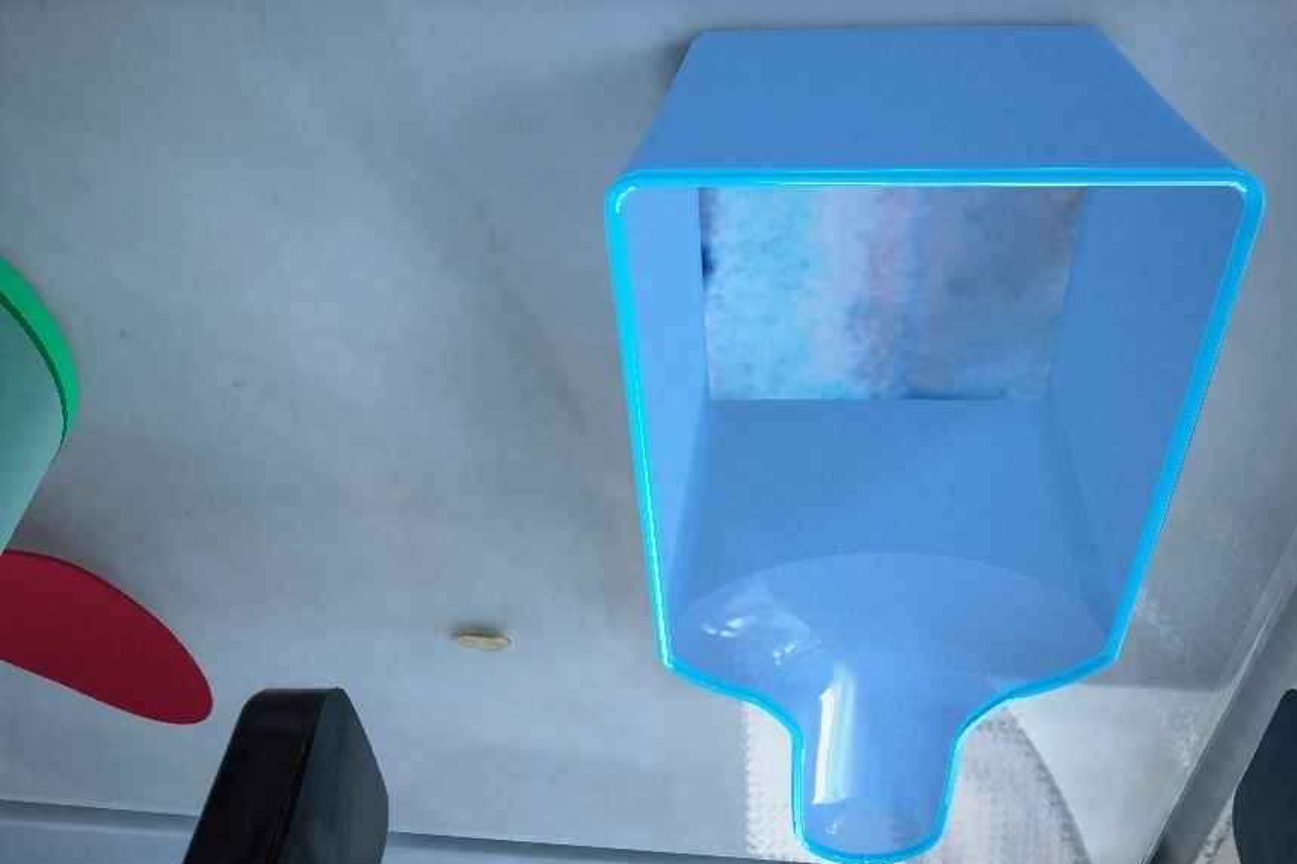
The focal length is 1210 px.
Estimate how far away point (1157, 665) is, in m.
0.23
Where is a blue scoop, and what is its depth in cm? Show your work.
Pixel: (758, 283)
Edge pixels: (773, 715), (990, 25)
Span in pixels = √((990 − 773)² + (715 − 25)²) = 723 px
Physical span ≈ 9.2 cm
Distance from the camera = focal length × physical span ÷ span in pixels = 1210 × 9.2 ÷ 723 = 15.4 cm
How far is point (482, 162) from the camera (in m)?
0.16
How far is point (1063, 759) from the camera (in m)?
0.26
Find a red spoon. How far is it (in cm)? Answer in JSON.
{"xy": [124, 672], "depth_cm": 23.1}
